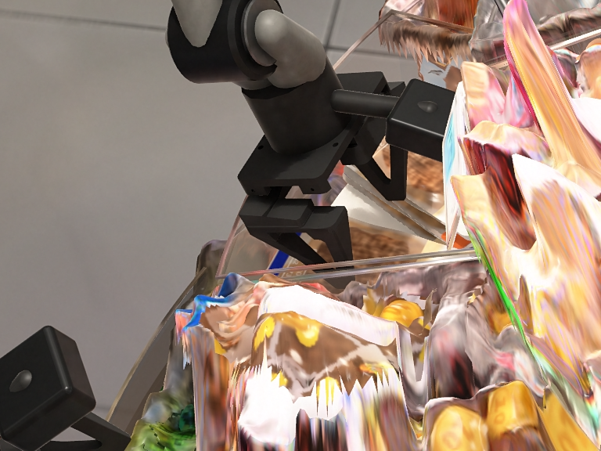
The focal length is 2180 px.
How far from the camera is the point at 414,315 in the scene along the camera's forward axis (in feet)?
4.280

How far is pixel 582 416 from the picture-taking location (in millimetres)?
1001

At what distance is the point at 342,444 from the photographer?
1.223m

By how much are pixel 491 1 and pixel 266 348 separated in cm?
23.1

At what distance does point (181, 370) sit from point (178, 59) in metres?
0.488

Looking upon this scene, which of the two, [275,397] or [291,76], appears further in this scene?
[291,76]

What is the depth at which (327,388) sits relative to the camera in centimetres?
122.7

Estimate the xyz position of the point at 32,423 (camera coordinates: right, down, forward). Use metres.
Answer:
(-0.119, 0.088, 0.966)

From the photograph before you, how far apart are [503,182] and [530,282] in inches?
2.79

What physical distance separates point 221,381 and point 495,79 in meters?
0.260

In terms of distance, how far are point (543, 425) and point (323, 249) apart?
26.2cm

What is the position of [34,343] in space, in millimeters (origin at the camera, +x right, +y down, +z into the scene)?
(-120, 53, 982)

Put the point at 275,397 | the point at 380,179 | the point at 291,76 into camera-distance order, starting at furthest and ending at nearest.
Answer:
the point at 380,179 → the point at 291,76 → the point at 275,397

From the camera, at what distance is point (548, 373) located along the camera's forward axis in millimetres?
1006

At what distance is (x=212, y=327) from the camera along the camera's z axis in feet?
4.242

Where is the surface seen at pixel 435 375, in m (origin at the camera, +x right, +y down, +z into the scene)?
(0.078, 0.087, 1.264)

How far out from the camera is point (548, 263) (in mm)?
1024

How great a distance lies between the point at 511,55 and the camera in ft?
3.529

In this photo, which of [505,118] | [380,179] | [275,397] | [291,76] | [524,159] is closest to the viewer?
[524,159]

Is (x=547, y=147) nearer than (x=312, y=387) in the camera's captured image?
Yes

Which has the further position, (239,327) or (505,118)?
(239,327)

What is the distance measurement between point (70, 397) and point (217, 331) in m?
0.336

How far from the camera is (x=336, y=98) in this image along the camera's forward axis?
1338 mm
